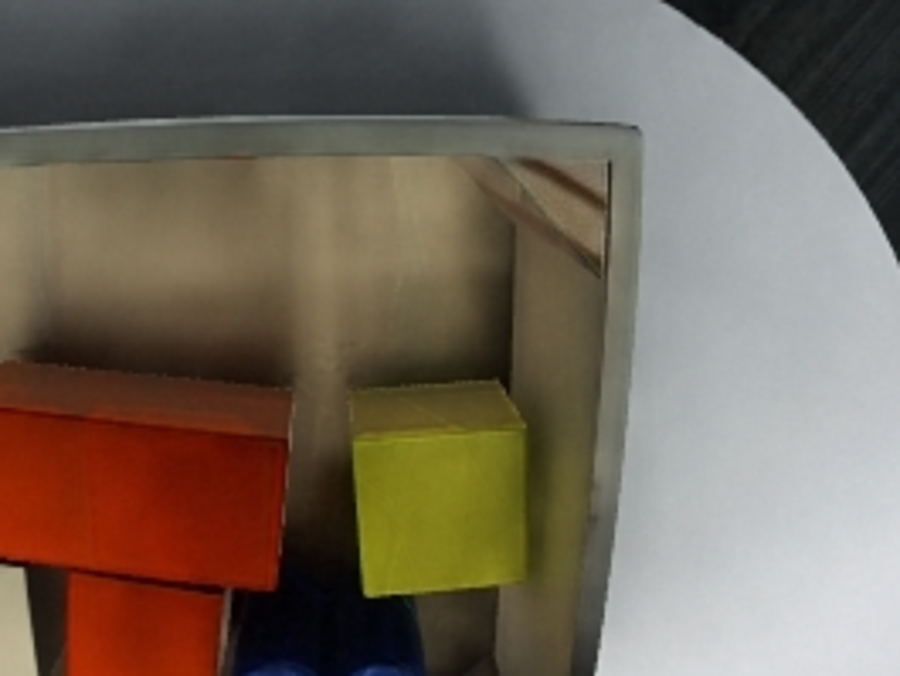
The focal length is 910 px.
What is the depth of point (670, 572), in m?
0.189
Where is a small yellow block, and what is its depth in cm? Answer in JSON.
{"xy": [453, 436], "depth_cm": 14.5}
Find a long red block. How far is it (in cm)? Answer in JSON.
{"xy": [32, 453], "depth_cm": 14.7}
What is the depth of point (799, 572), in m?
0.189
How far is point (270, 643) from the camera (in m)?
0.154
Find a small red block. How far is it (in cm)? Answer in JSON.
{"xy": [137, 630], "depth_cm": 15.6}
